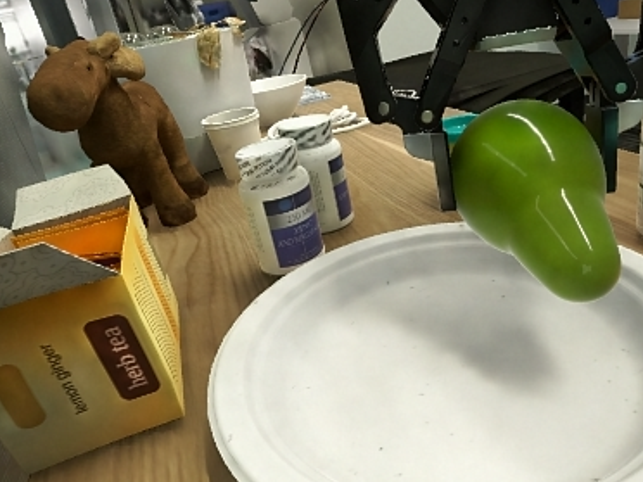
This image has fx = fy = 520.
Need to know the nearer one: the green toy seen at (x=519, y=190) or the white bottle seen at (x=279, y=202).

the green toy

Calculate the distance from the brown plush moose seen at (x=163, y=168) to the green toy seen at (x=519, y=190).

337 millimetres

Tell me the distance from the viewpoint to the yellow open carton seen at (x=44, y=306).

206 millimetres

